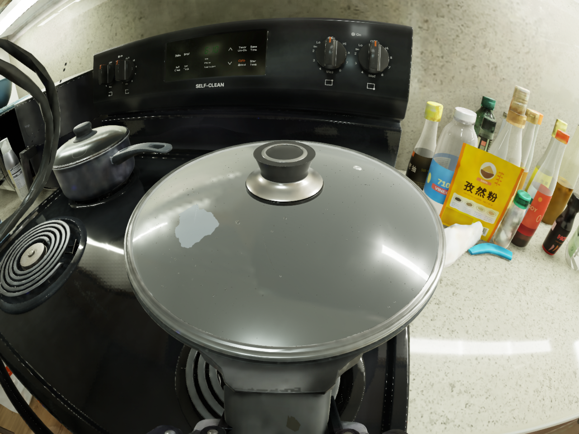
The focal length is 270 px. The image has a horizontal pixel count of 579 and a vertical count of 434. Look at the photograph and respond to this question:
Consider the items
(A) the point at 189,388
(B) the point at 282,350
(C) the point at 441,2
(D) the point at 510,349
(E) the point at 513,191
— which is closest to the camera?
(B) the point at 282,350

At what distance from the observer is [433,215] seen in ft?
0.683

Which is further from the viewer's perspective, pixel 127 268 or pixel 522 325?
pixel 522 325

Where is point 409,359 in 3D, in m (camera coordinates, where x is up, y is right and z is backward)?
(-0.141, 0.118, -0.228)

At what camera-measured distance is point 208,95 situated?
0.501m

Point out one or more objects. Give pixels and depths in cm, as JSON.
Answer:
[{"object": "grey pot", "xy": [86, 182], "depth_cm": 41.6}, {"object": "yellow spice bag", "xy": [478, 175], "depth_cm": 38.7}, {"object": "small black bottle", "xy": [555, 236], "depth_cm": 36.6}, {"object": "large glass lid", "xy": [254, 232], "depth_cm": 17.1}]

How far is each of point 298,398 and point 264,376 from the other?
0.065 feet

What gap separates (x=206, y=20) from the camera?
0.515 metres

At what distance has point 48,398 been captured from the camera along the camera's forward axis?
0.544ft

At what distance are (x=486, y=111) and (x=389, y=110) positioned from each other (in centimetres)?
24.7

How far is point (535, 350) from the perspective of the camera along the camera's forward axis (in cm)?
24.9

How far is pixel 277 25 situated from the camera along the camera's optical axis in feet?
1.353

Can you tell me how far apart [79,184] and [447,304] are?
657 millimetres

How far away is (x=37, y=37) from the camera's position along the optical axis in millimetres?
577

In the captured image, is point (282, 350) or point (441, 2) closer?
point (282, 350)

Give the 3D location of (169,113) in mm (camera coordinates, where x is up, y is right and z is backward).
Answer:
(242, -278, -565)

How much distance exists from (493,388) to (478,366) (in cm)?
3.8

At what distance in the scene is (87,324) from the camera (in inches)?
10.18
